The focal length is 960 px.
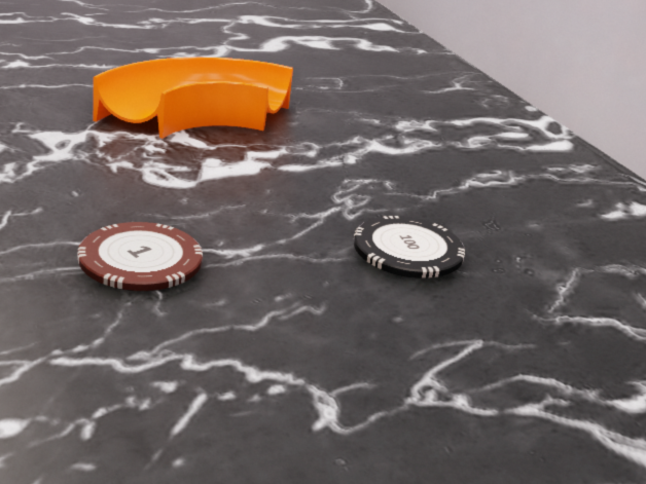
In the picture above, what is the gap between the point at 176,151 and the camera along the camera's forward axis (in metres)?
0.39

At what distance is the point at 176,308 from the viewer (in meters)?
0.29

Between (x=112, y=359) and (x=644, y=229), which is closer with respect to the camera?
(x=112, y=359)

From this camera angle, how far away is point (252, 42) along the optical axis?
0.52 meters

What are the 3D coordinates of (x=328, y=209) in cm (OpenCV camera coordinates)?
(0.2, -1.2, 36.0)

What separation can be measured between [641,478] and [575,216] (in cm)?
15.2

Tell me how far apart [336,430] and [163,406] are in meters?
0.05

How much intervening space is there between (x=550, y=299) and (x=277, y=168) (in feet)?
0.41

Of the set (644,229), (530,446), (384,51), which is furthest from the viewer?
(384,51)

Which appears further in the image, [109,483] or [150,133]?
[150,133]

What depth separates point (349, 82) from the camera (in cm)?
48.6

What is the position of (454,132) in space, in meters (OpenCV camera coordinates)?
(0.061, -0.051, 0.444)

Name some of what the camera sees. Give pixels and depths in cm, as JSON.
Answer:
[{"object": "small black-white disc", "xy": [383, 235], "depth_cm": 33.8}, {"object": "small reddish white disc", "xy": [141, 262], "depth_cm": 30.4}]

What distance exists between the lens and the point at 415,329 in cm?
29.5

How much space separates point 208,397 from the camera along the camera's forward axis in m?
0.26

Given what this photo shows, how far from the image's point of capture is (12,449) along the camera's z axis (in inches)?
9.05

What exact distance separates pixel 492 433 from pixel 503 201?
147mm

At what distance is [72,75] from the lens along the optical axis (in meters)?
0.45
